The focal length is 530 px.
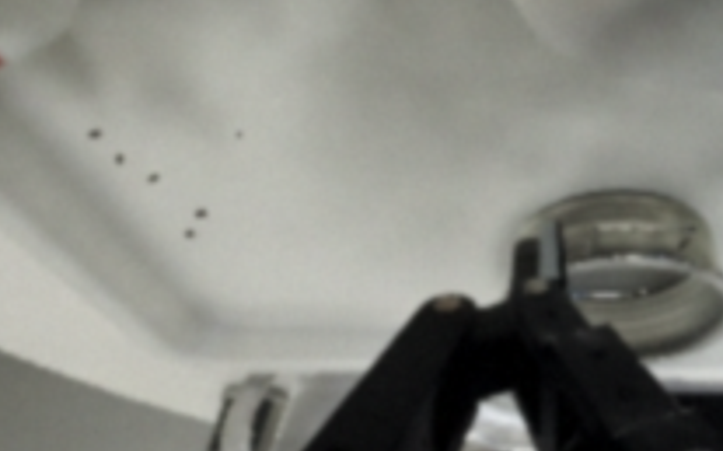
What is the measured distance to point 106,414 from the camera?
86.3 cm

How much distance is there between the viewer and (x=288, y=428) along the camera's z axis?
1.154 feet

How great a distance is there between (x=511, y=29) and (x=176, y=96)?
4.31 inches

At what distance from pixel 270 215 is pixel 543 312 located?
155 mm

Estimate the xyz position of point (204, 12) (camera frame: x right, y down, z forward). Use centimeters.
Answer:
(-3.8, -6.0, 16.3)

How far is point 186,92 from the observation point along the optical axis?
0.633 ft

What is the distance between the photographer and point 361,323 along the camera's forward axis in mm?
311

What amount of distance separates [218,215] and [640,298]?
189mm

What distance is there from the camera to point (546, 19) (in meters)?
0.08

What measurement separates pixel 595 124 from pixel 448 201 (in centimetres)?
7.0

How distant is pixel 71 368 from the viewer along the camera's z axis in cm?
45.5

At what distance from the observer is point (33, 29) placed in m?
0.12

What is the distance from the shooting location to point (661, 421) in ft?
0.22

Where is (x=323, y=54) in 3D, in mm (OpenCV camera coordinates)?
(-8, -51, 165)

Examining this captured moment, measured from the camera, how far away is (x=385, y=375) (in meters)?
0.10

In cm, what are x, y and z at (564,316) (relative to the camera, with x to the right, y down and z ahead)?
(4.1, 1.8, 10.2)
